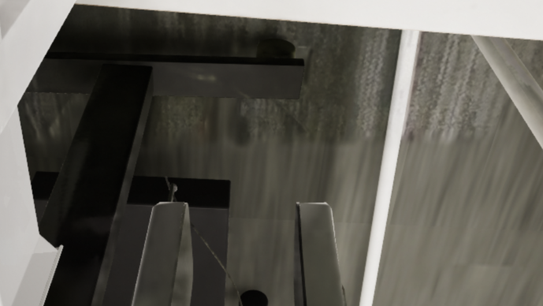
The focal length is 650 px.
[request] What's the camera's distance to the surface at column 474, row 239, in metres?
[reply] 1.58 meters
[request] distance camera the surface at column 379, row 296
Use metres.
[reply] 1.69 meters
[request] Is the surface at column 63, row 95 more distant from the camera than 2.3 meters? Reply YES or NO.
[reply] NO
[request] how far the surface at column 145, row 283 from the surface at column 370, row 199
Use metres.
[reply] 1.41 meters
